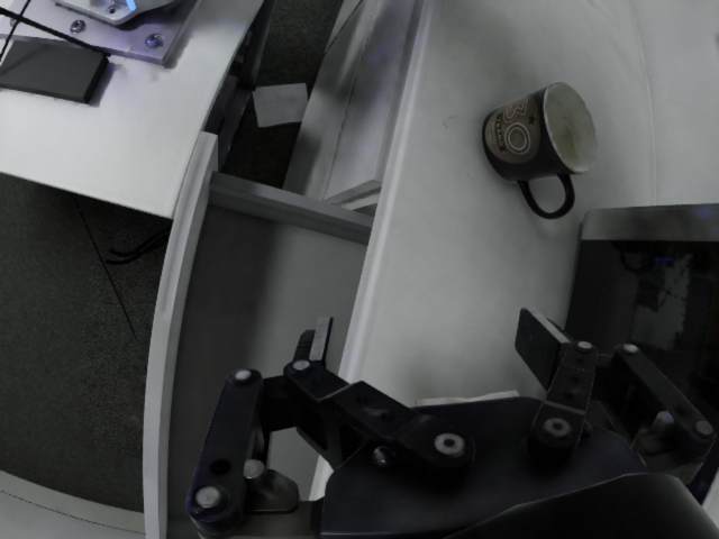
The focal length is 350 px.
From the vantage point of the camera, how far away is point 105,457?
91.7cm

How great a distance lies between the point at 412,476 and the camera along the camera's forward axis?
65 mm

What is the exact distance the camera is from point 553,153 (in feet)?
0.853

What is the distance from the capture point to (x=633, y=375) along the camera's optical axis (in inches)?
3.52

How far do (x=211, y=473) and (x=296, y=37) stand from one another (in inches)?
55.26

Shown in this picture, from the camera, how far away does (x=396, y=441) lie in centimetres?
6.8

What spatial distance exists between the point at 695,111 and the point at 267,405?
2.825ft

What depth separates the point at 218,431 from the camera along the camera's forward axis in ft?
0.255

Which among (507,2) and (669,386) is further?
(507,2)

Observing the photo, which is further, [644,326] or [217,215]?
[217,215]

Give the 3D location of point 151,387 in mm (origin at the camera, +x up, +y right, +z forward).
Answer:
(-113, -199, 284)

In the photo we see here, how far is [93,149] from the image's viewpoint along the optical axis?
31.2 centimetres

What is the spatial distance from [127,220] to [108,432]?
746 mm

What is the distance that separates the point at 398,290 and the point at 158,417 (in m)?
0.264

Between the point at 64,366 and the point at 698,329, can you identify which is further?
the point at 64,366

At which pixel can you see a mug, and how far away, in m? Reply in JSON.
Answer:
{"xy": [526, 135], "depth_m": 0.275}

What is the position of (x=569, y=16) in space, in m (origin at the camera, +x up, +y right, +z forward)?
(0.426, 0.352, 0.409)

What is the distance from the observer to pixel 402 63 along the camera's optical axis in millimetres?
366
